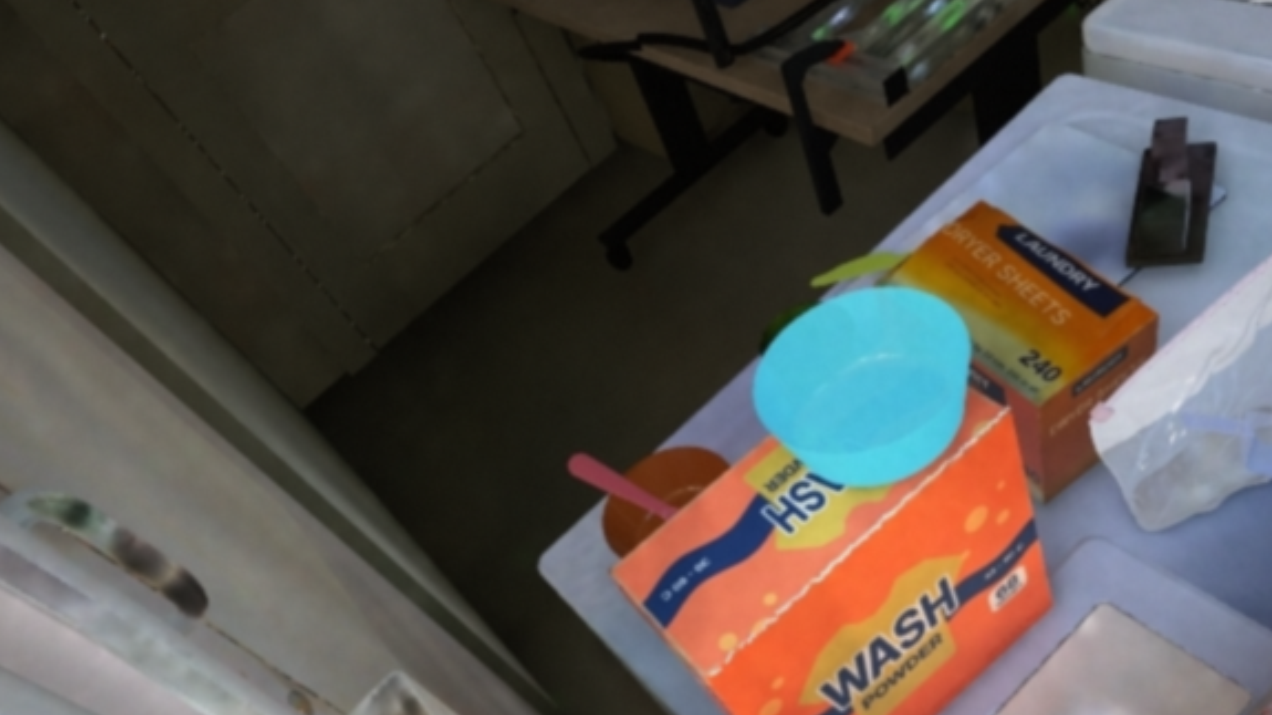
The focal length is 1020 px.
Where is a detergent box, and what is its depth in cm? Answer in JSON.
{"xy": [843, 627], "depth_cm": 57.5}
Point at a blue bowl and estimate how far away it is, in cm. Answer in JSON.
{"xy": [868, 366], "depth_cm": 60.9}
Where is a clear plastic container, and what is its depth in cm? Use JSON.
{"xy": [1222, 381], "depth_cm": 64.2}
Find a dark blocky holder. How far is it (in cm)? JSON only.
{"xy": [1153, 226], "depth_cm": 81.4}
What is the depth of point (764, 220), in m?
2.531
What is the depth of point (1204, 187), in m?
0.858
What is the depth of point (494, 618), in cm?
211.8
